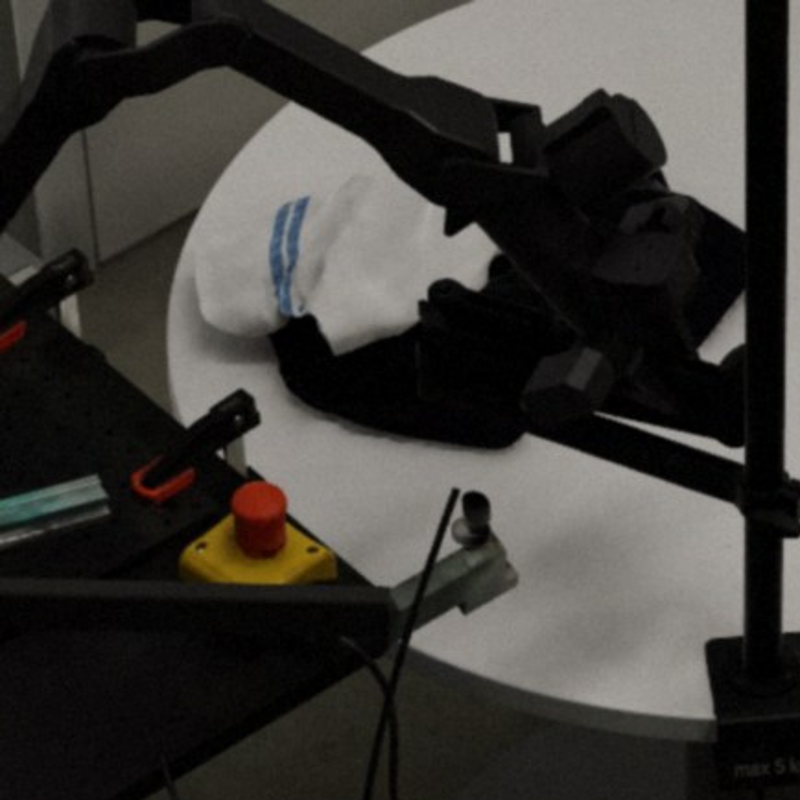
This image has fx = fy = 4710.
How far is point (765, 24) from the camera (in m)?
2.923
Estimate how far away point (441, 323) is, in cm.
325.4
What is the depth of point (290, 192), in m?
3.739
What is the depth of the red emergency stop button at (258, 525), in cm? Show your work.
Physical span ≈ 5.0 cm
Endpoints: (258, 481), (258, 556)
Apparent span = 556 − 481 = 75 px
Distance = focal length × physical span ÷ apparent span = 4710 × 5.0 ÷ 75 = 314.0 cm
